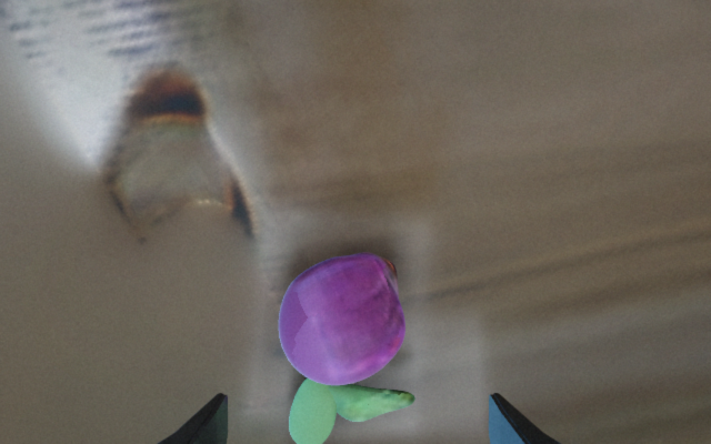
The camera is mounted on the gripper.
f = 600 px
nearer the camera? the spot at x=610, y=289 or the spot at x=47, y=91
Answer:
The spot at x=47, y=91 is nearer the lens.
is the spot at x=541, y=423 further away than 70 cm from cam
Return a boolean.
Answer:
False
The purple toy vegetable located at x=353, y=322 is how far from the camera?
Answer:
The purple toy vegetable located at x=353, y=322 sits about 21.4 cm away.
Which one is deeper in the image, the spot at x=570, y=415 or the spot at x=300, y=83?
Answer:
The spot at x=570, y=415, it's more distant.
In this photo, does the spot at x=209, y=269 lie less than 12 cm from the point the shot was taken from? Return a boolean.
Answer:
False
From the camera, how far is the spot at x=291, y=243?
Answer:
About 25.1 cm.
For the log: distance between the purple toy vegetable located at x=353, y=322 and the spot at x=291, y=243?
Answer:
They're about 5.2 cm apart.
